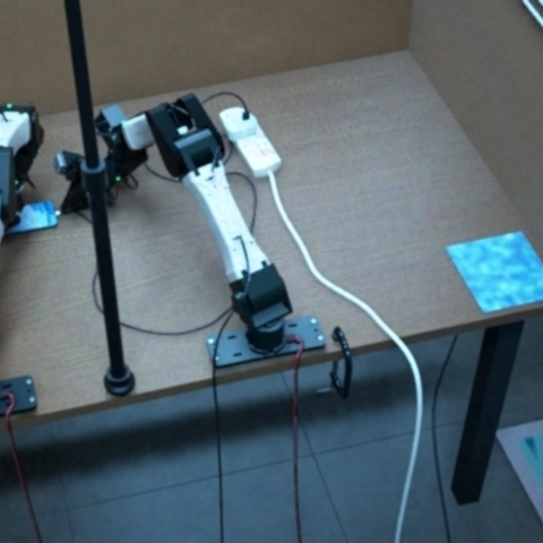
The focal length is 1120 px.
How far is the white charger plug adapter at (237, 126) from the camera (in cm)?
234.2
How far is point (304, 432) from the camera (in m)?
2.720
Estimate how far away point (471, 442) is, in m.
2.383
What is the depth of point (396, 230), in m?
2.140
